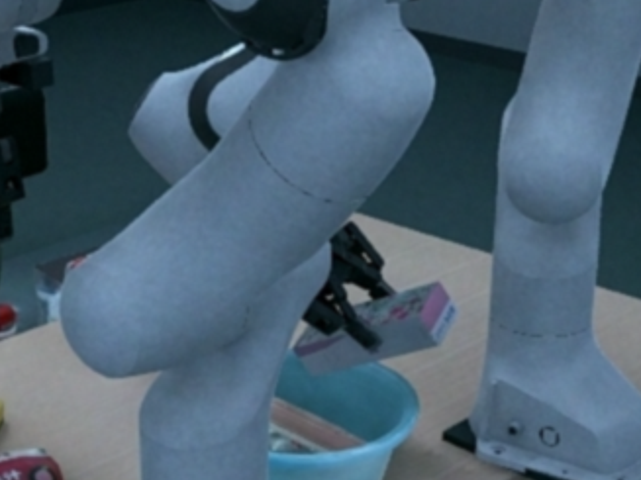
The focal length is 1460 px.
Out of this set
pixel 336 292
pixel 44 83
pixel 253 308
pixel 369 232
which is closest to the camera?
pixel 253 308

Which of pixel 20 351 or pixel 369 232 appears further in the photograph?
pixel 369 232

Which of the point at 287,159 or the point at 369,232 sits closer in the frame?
the point at 287,159

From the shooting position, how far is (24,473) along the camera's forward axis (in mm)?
1504

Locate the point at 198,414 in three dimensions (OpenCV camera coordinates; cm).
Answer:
(-9.9, 14.2, 118.8)

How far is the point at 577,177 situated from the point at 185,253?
483 millimetres

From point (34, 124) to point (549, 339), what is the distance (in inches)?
37.31

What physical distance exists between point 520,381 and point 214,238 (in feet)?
1.96

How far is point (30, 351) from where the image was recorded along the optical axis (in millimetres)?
1827

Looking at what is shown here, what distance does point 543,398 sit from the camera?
5.095 feet

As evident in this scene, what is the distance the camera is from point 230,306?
109.9 cm

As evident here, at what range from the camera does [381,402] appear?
158.9cm

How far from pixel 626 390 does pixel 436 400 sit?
244 millimetres

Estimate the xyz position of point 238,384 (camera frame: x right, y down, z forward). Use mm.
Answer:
(-68, 119, 1198)

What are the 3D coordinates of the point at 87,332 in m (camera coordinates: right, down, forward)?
(-0.175, 0.069, 1.091)

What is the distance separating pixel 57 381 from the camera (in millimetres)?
1754

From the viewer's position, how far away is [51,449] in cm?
160.1

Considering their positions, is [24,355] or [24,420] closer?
[24,420]

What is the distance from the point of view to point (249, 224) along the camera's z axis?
41.36 inches

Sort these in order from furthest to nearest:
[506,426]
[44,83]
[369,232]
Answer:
[369,232] > [506,426] > [44,83]

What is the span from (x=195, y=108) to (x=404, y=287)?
0.73 metres

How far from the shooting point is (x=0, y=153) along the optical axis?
132.8 cm

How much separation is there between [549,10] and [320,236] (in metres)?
0.50
